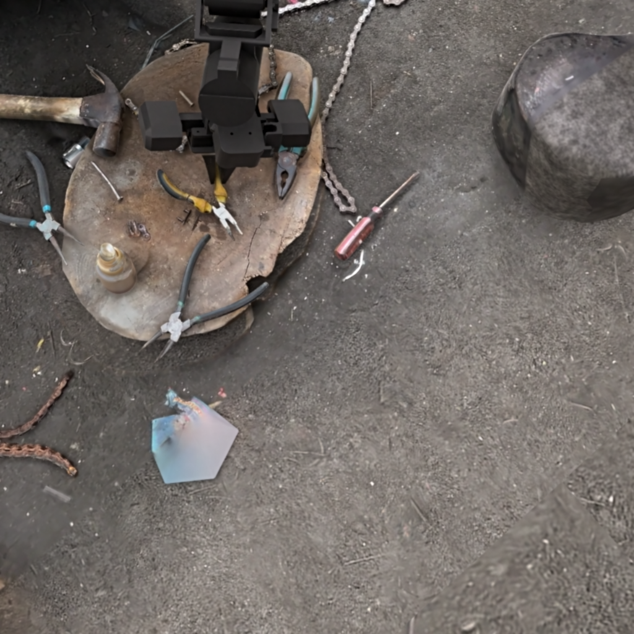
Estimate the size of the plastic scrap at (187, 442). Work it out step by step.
Real size ≈ 9.9 cm
Edges: (170, 482), (205, 404)
Apparent size = √((205 - 170)² + (482 - 404)²) = 85 px
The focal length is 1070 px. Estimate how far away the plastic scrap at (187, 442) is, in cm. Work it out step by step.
Depth = focal length · real size / apparent size = 1070 · 9.9 / 85 = 124.6 cm
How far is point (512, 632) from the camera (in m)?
1.243
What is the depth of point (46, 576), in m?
1.226
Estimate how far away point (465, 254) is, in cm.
132.8
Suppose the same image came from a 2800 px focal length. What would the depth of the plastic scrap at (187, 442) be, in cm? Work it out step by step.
Depth = focal length · real size / apparent size = 2800 · 9.9 / 85 = 326.1 cm
